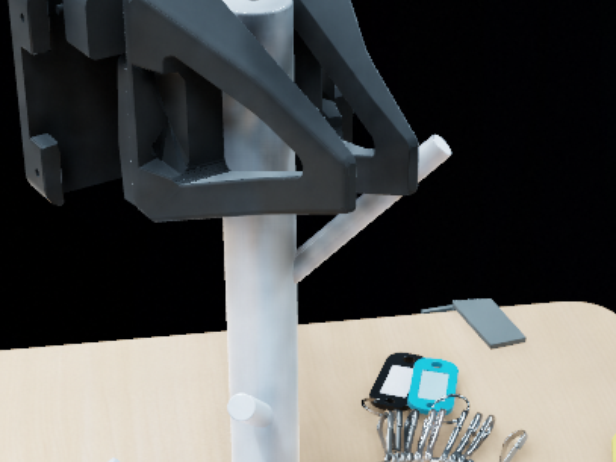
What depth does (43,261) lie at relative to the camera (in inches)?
67.35

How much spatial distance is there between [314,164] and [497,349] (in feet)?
1.316

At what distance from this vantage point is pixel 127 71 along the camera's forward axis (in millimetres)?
404

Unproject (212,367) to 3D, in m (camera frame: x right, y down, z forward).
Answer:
(-0.046, 0.065, 0.748)

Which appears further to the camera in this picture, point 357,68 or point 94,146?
point 94,146

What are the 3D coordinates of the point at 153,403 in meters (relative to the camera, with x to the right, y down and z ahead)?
(-0.071, 0.080, 0.720)

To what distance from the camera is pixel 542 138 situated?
1692 millimetres

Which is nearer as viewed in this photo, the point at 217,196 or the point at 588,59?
the point at 217,196

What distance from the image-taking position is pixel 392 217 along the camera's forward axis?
67.96 inches

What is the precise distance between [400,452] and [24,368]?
0.199 metres

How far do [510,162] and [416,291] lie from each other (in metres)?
0.186

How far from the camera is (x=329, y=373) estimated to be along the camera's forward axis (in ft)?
2.425

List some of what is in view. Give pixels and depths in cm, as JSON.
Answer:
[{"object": "white peg stand", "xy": [261, 374], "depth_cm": 44.3}]

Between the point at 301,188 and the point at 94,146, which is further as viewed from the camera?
the point at 94,146

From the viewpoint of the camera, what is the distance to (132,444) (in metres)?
0.690

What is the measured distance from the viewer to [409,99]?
167.8cm

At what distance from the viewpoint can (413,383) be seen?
0.716m

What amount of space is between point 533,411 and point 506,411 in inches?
0.48
